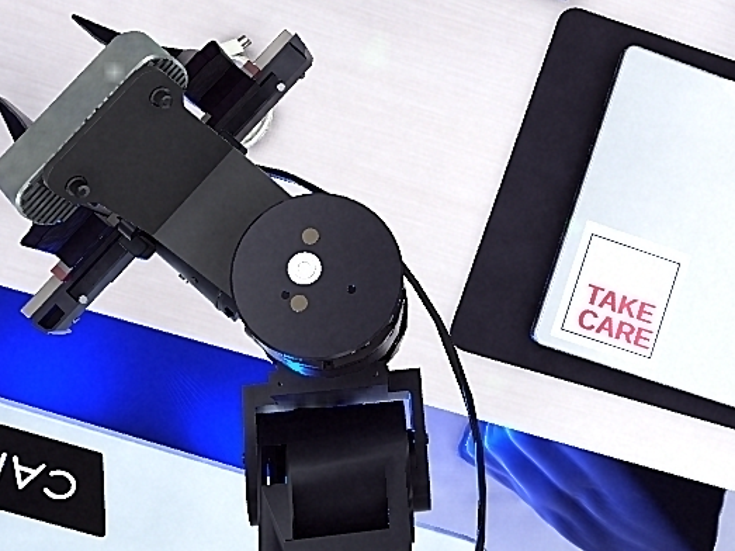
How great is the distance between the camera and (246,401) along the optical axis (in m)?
0.414

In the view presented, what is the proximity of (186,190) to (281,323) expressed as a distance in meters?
0.081

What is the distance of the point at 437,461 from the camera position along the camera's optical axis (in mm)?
1463

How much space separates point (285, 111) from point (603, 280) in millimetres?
259

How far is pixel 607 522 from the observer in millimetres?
1046

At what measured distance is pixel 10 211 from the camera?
2.293ft

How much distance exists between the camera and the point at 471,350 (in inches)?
27.53

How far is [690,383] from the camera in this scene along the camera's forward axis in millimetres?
682

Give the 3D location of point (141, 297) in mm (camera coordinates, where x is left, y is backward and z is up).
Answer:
(156, -701, -14)

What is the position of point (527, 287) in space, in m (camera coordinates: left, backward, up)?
(-0.118, -0.697, -0.009)

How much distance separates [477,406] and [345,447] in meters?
0.321

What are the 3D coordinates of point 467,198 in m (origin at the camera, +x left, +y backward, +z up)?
(-0.073, -0.697, 0.056)

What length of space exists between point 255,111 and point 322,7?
0.905 feet

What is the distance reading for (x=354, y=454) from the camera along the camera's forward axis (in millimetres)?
395

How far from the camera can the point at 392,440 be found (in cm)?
39.7

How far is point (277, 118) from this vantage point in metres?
0.695
